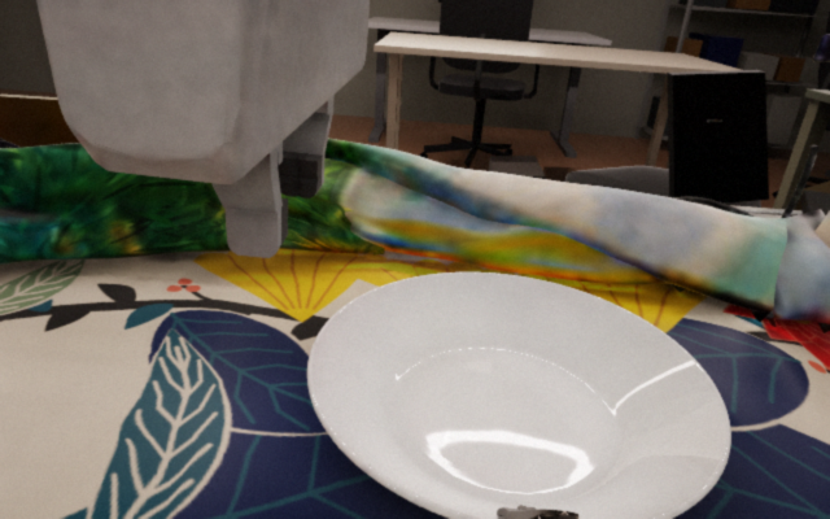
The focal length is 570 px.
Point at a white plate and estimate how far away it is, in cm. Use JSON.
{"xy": [445, 373], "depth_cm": 33.0}
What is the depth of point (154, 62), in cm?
11.3
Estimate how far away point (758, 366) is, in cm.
35.6
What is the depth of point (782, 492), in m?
0.273
